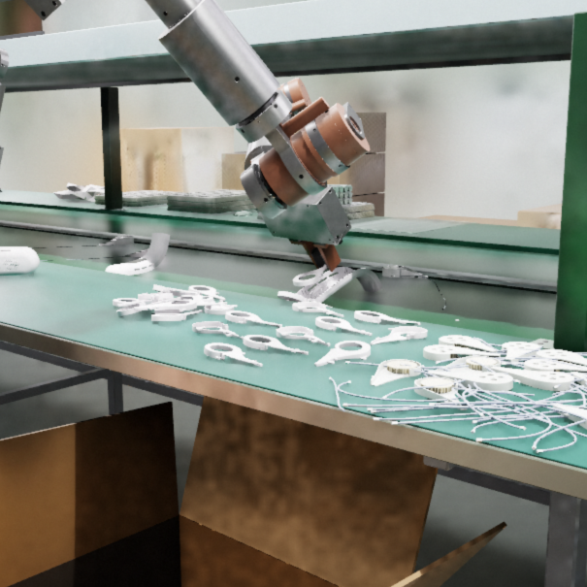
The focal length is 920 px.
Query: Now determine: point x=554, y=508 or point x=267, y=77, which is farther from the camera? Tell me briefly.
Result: Point x=554, y=508 is the more distant one.
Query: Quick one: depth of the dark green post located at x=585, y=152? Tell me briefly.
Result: About 3.6 feet.
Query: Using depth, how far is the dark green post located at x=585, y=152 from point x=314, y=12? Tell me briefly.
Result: About 1.6 feet, straight-line.
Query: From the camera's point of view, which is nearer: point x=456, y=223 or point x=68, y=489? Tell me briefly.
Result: Point x=68, y=489 is nearer.
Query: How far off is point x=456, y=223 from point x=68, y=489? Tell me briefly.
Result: It's about 5.4 feet.
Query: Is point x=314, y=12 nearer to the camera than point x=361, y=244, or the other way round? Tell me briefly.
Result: Point x=314, y=12, I think.
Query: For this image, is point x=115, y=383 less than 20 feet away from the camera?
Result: yes
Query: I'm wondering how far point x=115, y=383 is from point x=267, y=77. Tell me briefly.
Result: That's roughly 7.6 feet.
